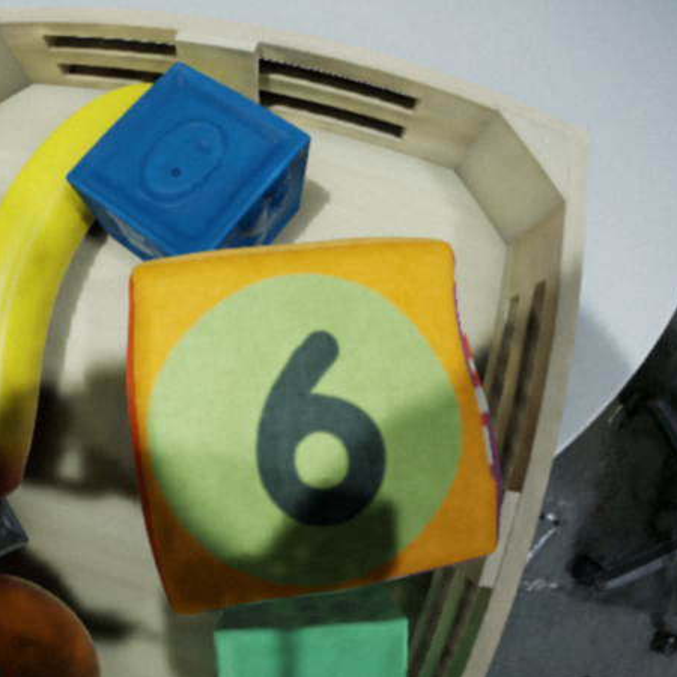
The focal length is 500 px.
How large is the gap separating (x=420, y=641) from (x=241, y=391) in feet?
0.434

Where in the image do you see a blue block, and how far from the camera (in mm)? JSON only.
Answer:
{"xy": [185, 197], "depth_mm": 136}

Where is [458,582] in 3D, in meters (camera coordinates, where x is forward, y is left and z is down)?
(0.154, -0.043, 0.083)

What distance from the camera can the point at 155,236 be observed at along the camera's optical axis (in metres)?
0.130

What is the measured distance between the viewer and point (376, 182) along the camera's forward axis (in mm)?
200

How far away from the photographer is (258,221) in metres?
0.151

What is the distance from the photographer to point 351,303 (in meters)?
0.107

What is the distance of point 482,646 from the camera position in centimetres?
12.8

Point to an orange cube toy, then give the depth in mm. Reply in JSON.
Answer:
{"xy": [345, 477], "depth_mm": 100}

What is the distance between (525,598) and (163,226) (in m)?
1.081

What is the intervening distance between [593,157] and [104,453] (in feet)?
0.881

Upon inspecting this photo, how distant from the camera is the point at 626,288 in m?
0.217

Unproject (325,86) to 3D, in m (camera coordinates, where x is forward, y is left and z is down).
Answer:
(0.173, 0.003, -0.096)

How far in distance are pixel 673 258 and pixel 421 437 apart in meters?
0.214

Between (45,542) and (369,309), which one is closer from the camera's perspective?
(369,309)

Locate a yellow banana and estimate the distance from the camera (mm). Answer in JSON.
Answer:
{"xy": [6, 408], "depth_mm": 139}

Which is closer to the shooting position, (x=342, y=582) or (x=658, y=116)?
(x=342, y=582)

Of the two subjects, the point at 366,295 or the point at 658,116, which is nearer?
the point at 366,295

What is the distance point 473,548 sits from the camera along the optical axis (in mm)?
103

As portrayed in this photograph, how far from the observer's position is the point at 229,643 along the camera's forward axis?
11.5 cm
